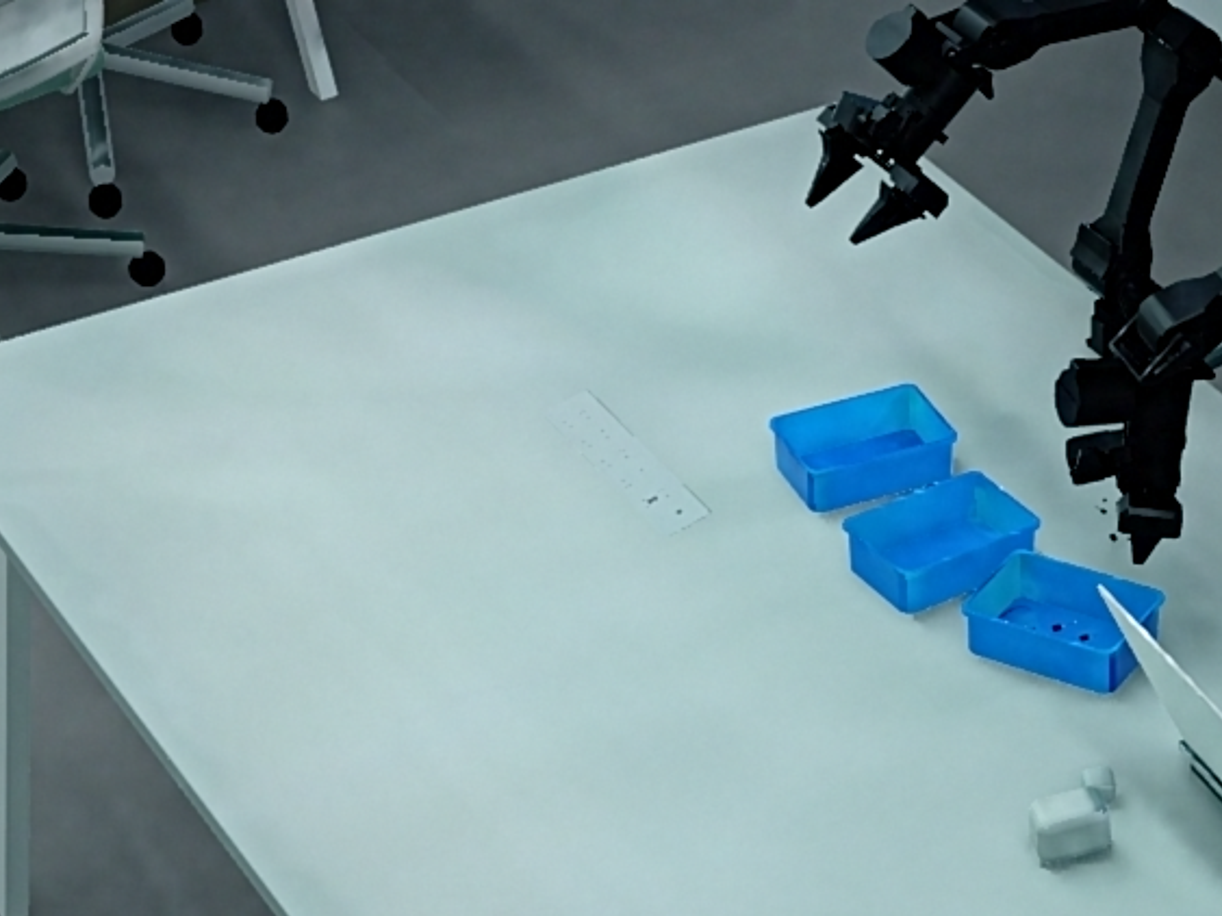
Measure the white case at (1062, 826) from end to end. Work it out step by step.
Actual size ~ 7.6 cm
Opposite edges: (1028, 835), (1108, 815)
Size in the image = sqrt((1108 - 1028)**2 + (835 - 815)**2) = 82 px
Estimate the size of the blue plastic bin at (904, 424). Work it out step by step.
Actual size ~ 18.6 cm
Opposite edges: (777, 469), (950, 426)
Size in the image = sqrt((950 - 777)**2 + (469 - 426)**2) = 178 px
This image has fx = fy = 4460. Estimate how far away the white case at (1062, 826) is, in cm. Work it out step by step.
Depth = focal length * actual size / size in the image = 4460 * 7.6 / 82 = 413.4 cm
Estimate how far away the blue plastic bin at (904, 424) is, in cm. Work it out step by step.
Depth = focal length * actual size / size in the image = 4460 * 18.6 / 178 = 466.0 cm
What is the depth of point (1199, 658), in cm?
437.5
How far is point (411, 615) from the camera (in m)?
4.53
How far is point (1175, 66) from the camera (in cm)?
465.9
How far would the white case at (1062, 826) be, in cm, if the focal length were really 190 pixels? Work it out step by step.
Depth = focal length * actual size / size in the image = 190 * 7.6 / 82 = 17.6 cm
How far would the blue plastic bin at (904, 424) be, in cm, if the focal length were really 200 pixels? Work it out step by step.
Depth = focal length * actual size / size in the image = 200 * 18.6 / 178 = 20.9 cm
